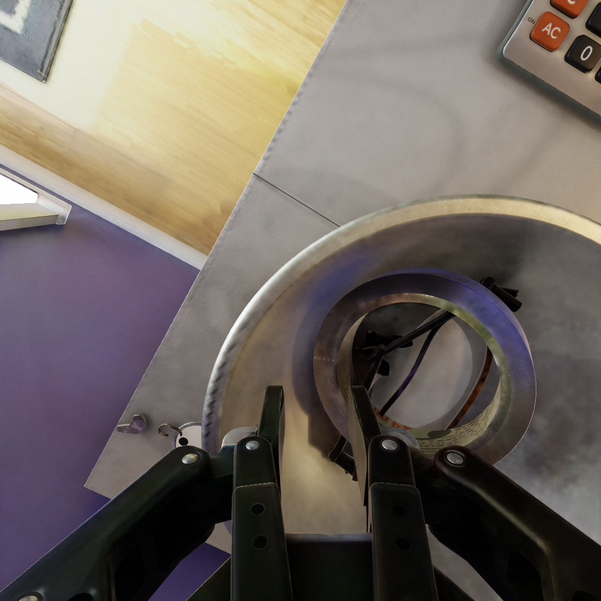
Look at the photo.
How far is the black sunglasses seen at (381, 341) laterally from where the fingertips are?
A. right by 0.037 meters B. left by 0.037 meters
A
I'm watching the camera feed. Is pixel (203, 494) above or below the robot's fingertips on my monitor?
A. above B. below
B
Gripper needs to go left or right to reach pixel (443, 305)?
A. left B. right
B
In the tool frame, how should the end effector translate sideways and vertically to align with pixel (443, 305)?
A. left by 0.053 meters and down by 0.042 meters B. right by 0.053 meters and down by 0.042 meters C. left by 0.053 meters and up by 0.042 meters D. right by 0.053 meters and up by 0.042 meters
D
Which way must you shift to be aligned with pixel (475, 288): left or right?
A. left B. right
B
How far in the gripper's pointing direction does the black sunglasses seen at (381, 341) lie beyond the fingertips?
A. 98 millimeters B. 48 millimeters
B
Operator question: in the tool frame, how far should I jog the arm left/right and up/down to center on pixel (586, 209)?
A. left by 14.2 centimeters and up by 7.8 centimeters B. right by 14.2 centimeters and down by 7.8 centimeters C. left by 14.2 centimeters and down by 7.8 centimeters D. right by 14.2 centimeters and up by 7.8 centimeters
D
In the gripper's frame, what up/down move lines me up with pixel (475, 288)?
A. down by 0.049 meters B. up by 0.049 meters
B
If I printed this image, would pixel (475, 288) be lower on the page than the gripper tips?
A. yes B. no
B
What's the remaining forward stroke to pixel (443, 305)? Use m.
0.008 meters
